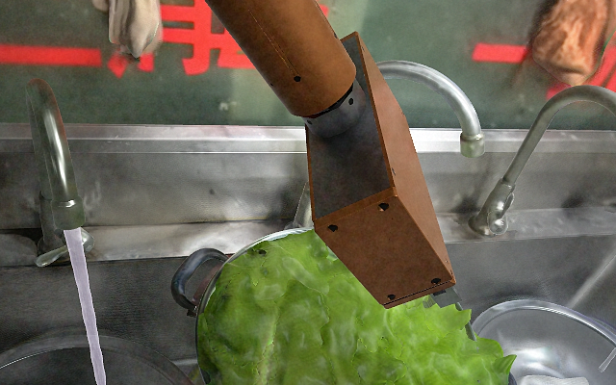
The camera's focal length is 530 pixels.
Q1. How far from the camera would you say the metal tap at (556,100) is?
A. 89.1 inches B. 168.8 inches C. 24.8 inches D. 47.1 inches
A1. C. 24.8 inches

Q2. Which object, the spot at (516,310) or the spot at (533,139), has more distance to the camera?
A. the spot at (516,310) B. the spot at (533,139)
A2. A. the spot at (516,310)

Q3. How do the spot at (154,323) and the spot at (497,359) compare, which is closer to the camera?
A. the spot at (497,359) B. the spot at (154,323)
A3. A. the spot at (497,359)

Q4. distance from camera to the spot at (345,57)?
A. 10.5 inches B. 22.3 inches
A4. A. 10.5 inches

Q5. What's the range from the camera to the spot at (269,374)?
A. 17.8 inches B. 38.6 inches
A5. A. 17.8 inches

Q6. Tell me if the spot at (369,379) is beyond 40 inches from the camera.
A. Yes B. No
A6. B. No

